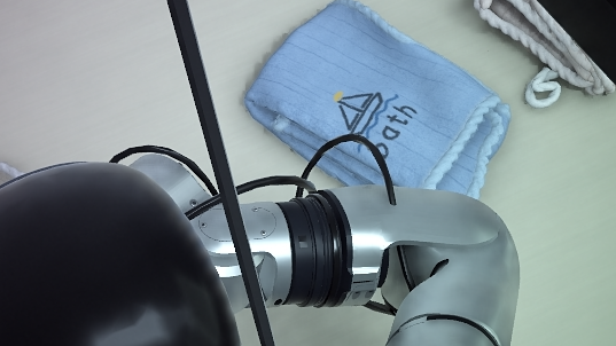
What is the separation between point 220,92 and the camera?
150.5 cm

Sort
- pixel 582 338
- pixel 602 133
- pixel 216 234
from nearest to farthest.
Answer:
1. pixel 216 234
2. pixel 582 338
3. pixel 602 133

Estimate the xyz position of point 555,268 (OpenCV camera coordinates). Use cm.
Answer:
(17.0, 6.6, 140.5)

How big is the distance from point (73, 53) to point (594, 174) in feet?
1.301

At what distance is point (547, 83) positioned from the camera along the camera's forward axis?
1486mm

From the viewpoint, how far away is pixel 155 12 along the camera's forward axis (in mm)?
1553

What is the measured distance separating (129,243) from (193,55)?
0.227m

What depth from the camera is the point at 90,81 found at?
59.63 inches

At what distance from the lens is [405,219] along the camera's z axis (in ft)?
3.797

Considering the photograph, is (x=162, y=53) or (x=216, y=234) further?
(x=162, y=53)

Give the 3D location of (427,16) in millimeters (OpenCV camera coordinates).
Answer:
(90, -118, 1542)

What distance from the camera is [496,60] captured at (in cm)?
151.5

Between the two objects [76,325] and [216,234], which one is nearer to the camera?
[76,325]

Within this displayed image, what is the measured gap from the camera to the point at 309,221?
45.09 inches

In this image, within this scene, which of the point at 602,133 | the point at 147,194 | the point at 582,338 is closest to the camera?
the point at 147,194

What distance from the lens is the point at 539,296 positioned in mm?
1393

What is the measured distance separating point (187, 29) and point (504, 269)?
1.913 feet

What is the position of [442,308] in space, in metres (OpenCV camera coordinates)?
(0.071, 0.072, 1.080)

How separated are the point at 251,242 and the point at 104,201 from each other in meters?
0.297

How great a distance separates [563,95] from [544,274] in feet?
0.516

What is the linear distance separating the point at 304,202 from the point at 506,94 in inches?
14.82

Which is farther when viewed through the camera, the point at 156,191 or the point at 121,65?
the point at 121,65

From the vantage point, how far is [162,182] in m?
1.144
